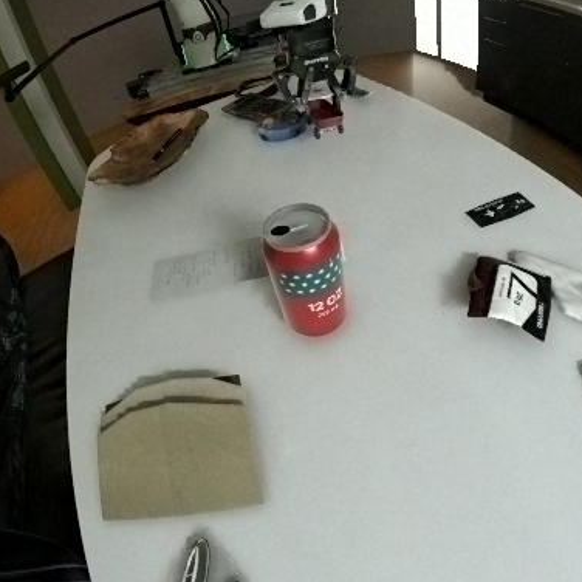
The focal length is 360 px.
Input: Find the depth of the brown wooden bowl near (143, 141). Reply in plain English.
Output: The camera sees the brown wooden bowl near (143, 141) at a depth of 739 millimetres.
Input: Find the depth of the spot at pixel (489, 299). Reply in plain English.
Output: The camera sees the spot at pixel (489, 299) at a depth of 312 millimetres.
Input: Find the depth of the spot at pixel (571, 375). Reply in plain English.
Output: The camera sees the spot at pixel (571, 375) at a depth of 270 millimetres.
Input: Find the depth of the spot at pixel (265, 144). Reply in plain English.
Output: The camera sees the spot at pixel (265, 144) at a depth of 653 millimetres.
Input: Find the depth of the spot at pixel (401, 409). Reply in plain English.
Output: The camera sees the spot at pixel (401, 409) at a depth of 295 millimetres.
Input: Find the depth of the spot at pixel (352, 556). Reply in plain English.
Output: The camera sees the spot at pixel (352, 556) at a depth of 224 millimetres.
Input: Range to the spot at pixel (488, 171)? Reply in plain English.
Output: The spot at pixel (488, 171) is at a depth of 486 millimetres.
